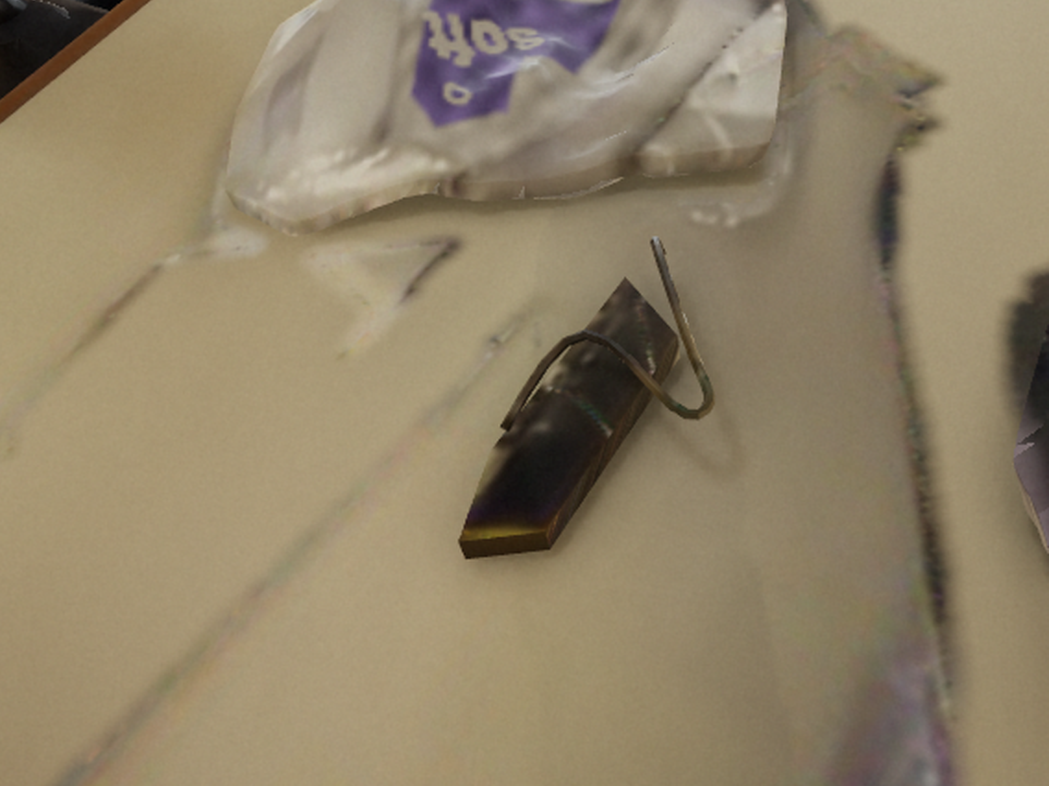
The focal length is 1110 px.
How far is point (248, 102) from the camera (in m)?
0.230
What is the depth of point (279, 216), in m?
0.209
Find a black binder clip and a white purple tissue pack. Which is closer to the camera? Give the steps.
Black binder clip: at (560, 464), depth ≈ 16.0 cm
White purple tissue pack: at (449, 65), depth ≈ 21.5 cm
Comparison: 16.0 < 21.5
Closer to the camera: black binder clip
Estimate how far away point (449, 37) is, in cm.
21.8
